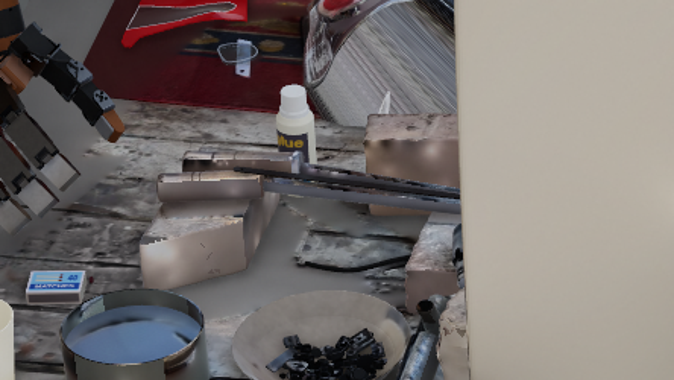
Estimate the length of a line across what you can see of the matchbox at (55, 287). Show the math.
Real span ≈ 7.0 cm
Opposite edges: (27, 287), (86, 287)
Apparent span = 86 − 27 = 59 px
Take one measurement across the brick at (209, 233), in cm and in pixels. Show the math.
Real span ≈ 9.4 cm
Opposite edges: (206, 200), (214, 277)
Apparent span = √((214 − 206)² + (277 − 200)²) = 77 px
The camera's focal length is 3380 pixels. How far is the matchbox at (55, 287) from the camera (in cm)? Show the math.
Depth = focal length × real span ÷ apparent span = 3380 × 7.0 ÷ 59 = 401.0 cm
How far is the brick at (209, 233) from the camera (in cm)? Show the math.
Depth = focal length × real span ÷ apparent span = 3380 × 9.4 ÷ 77 = 412.6 cm
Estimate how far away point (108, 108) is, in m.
4.07
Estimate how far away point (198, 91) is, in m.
4.45
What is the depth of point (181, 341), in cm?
386.4
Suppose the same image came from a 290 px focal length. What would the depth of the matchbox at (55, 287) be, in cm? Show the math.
Depth = focal length × real span ÷ apparent span = 290 × 7.0 ÷ 59 = 34.4 cm
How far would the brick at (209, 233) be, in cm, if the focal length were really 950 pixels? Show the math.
Depth = focal length × real span ÷ apparent span = 950 × 9.4 ÷ 77 = 116.0 cm
